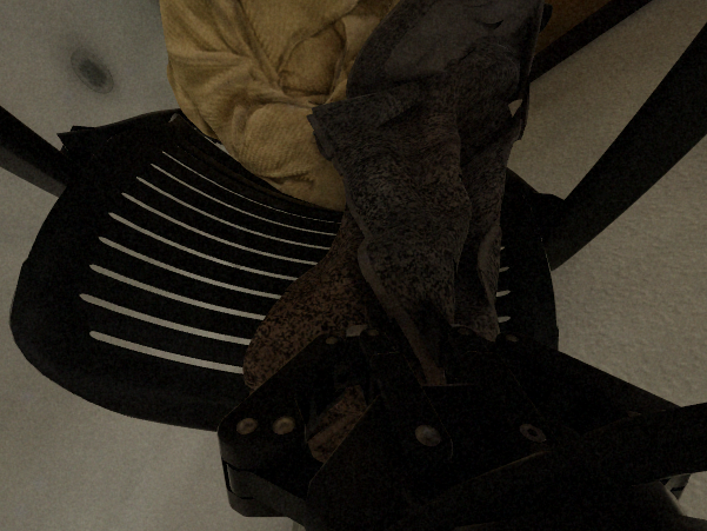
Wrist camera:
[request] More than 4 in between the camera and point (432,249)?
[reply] yes
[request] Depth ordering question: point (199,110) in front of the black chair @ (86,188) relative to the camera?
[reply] no
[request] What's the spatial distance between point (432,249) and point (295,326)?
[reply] approx. 10.3 cm
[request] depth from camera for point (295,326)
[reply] approx. 18.3 cm
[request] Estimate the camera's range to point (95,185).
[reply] approx. 25.2 cm
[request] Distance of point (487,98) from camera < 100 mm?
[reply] no
